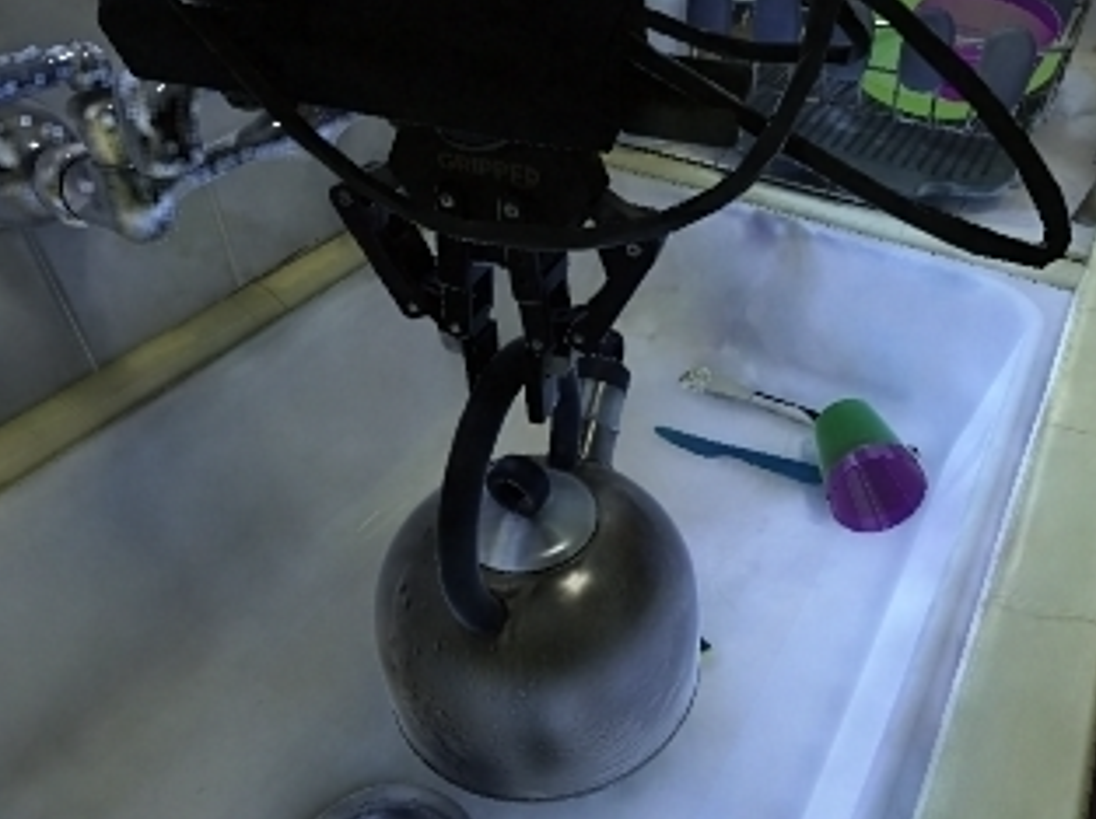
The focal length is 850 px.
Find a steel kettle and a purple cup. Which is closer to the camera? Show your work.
Steel kettle: pixel (558, 708), depth ~ 41.4 cm
Purple cup: pixel (863, 491), depth ~ 72.2 cm
Compare the depths: 41.4 < 72.2
Closer: steel kettle
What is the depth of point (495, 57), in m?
0.191
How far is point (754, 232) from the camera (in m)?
0.749
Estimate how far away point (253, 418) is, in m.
0.573
